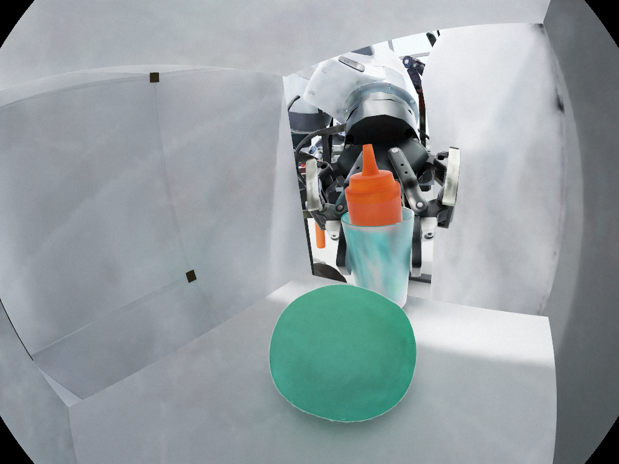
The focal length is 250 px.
Kindly provide the distance between the spot at (184, 52) and the orange squeeze bottle at (373, 206). Measure in cm. Just the number.
16.1
How far back from the lens is the orange squeeze bottle at (373, 206) in cm? Just the number.
13.6
the camera and the spot at (140, 177) more than 6 centimetres apart?
yes
What depth would a depth sensor at the camera report for the spot at (360, 183) in cm? Just the number.
13.7
Guess how far the spot at (184, 52) is from the lens. Measure in cm. Just the number.
12.1
